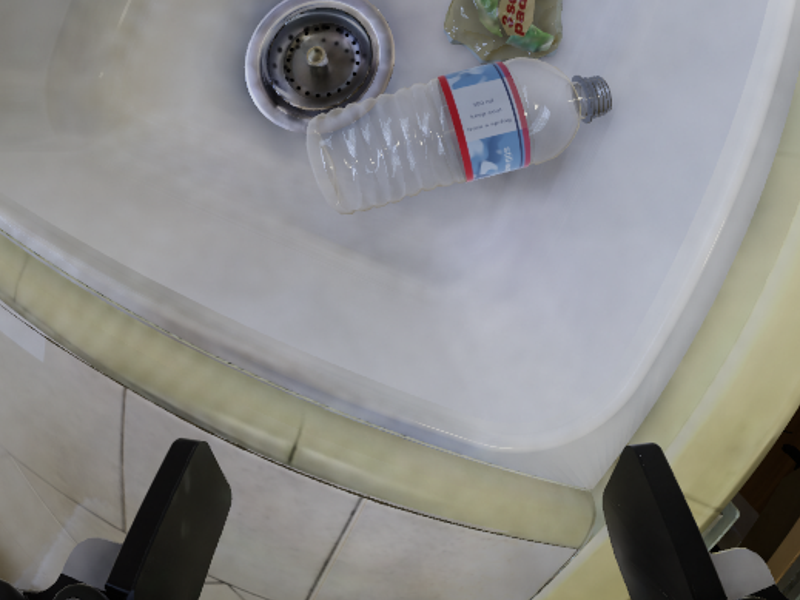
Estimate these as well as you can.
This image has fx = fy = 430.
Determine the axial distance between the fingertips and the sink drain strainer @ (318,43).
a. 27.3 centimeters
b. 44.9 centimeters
a
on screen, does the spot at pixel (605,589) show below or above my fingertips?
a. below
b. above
a
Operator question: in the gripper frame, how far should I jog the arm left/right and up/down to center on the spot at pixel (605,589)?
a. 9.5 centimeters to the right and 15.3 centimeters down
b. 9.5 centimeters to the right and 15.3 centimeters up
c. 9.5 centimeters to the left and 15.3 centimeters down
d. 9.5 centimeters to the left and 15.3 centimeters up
a
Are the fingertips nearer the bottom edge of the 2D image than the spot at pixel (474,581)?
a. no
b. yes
a
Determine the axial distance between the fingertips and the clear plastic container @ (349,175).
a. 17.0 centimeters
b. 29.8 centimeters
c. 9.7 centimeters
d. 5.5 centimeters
a
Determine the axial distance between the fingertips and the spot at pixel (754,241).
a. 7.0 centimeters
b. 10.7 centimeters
a
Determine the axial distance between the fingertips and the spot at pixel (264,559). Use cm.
2.1 centimeters
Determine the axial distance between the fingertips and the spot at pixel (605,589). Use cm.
1.2 centimeters
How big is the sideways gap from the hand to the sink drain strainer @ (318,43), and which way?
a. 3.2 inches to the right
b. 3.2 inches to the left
b
